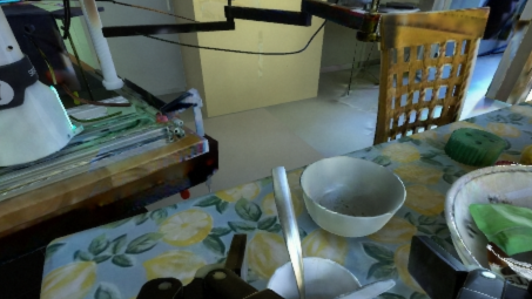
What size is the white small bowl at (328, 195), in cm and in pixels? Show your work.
True size ≈ 14.0 cm
Edges: (302, 196), (405, 196)
Size in the image = 405 - 302 = 103 px
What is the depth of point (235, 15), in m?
0.779
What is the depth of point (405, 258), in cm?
40.3
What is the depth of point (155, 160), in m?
0.585
